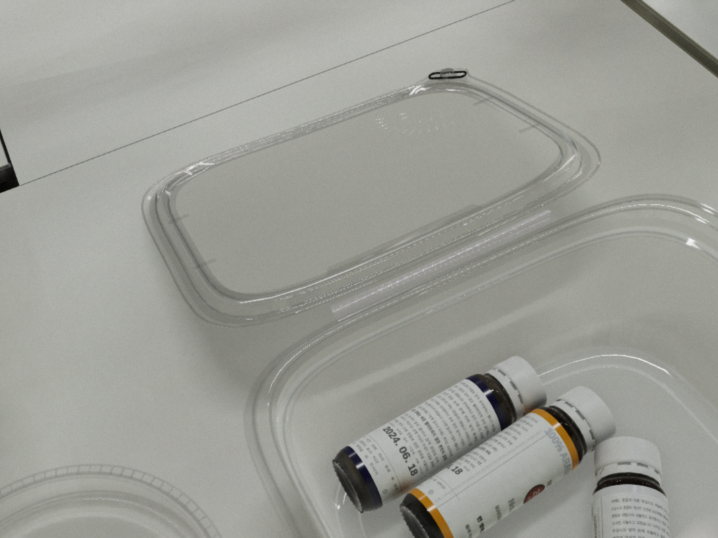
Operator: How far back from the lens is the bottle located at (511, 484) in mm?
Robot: ~312 millimetres.
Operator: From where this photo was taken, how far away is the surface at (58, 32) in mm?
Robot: ~545 millimetres.
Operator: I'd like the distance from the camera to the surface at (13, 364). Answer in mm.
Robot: ~390 millimetres.
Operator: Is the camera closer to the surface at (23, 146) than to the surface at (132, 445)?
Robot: No.
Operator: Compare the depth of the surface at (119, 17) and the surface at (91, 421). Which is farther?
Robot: The surface at (119, 17).
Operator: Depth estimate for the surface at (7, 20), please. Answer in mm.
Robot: ~558 millimetres.
